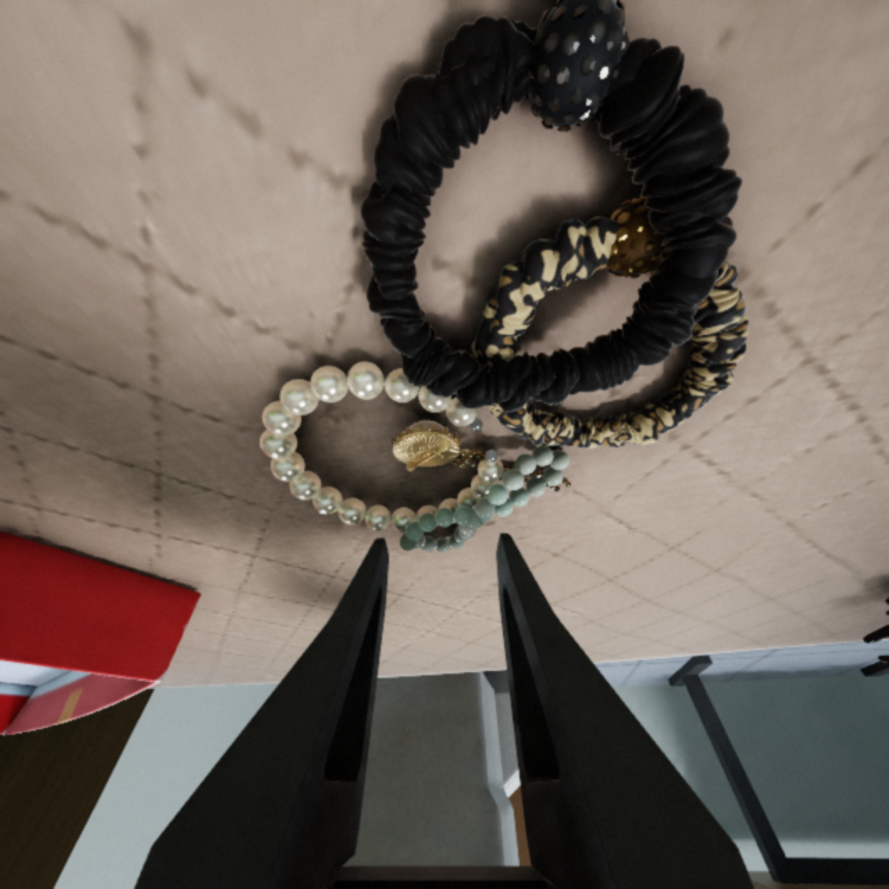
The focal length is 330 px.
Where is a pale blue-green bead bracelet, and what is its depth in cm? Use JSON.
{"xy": [468, 522], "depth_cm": 10.0}
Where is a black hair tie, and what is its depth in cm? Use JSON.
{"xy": [634, 84], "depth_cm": 4.1}
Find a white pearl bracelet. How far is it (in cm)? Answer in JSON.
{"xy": [364, 377], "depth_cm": 7.3}
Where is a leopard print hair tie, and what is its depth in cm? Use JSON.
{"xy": [710, 363], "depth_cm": 7.3}
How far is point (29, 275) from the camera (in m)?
0.06
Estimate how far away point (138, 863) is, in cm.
98.2
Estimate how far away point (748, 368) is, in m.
0.08
